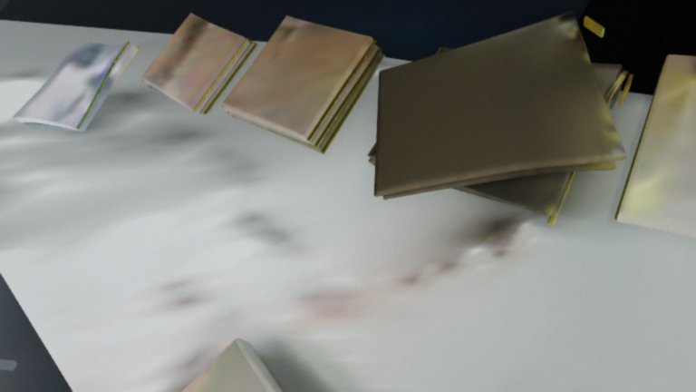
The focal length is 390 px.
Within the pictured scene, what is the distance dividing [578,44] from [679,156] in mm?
273

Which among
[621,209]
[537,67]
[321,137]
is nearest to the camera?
[621,209]

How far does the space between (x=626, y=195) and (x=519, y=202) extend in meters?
0.171

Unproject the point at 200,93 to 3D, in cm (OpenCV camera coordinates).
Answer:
(-52.6, -36.8, 140.6)

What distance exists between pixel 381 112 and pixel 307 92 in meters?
0.299

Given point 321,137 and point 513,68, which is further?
point 321,137

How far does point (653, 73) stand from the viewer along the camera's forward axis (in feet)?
4.163

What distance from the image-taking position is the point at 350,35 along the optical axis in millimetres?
1150

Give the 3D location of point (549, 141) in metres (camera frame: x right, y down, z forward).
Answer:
(0.363, -0.099, 0.708)

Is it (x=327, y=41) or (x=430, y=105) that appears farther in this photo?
(x=327, y=41)

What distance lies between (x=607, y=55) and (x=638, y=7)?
22.9 cm

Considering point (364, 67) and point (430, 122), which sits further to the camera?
point (364, 67)

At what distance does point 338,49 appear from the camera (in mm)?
1145

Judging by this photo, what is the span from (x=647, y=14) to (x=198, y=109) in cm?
161.2

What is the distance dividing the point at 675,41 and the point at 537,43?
2.803 ft

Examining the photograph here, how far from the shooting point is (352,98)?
112.9 cm

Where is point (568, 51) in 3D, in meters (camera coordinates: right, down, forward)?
(0.430, -0.282, 0.767)

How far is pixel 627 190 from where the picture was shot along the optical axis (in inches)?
26.98

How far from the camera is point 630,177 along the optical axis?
698 millimetres

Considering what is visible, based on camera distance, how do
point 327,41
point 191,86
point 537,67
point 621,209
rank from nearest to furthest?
point 621,209
point 537,67
point 327,41
point 191,86

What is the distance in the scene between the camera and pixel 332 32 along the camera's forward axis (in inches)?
47.11

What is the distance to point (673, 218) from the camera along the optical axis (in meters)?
0.630

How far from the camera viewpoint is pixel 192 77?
4.834 feet
